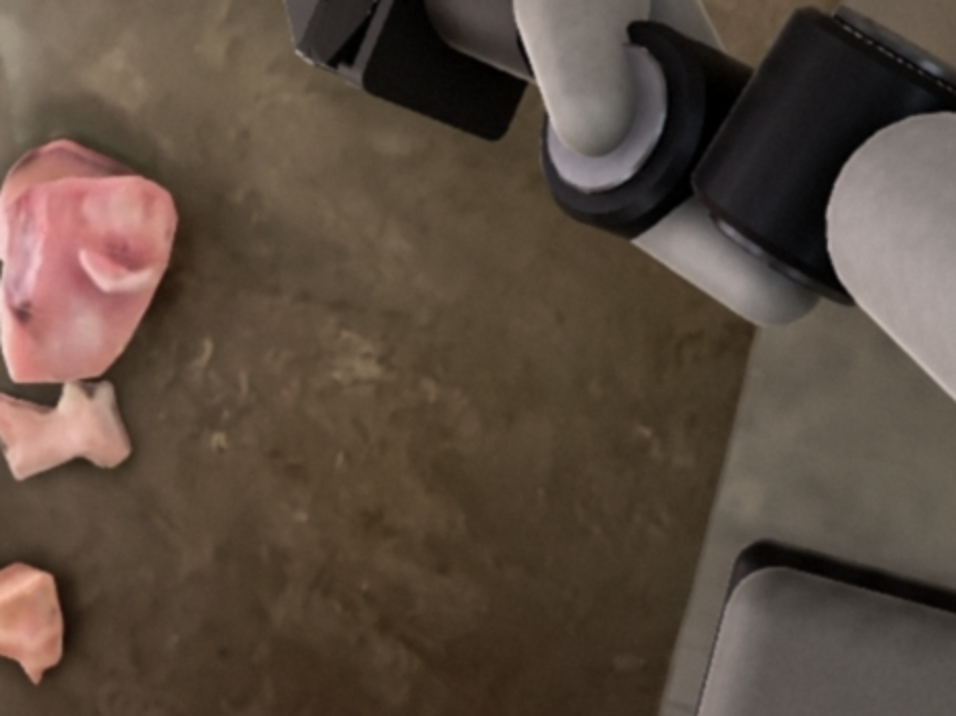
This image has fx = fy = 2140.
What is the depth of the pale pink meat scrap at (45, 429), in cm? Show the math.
Physical size ≈ 5.2 cm
Opposite edges: (0, 436), (119, 419)
Apparent size = √((119 - 0)² + (436 - 419)²) = 120 px
Depth = focal length × physical size / apparent size = 2140 × 5.2 / 120 = 92.7 cm
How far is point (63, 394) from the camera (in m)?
0.896
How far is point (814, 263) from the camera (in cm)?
52.8
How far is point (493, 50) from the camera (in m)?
0.636
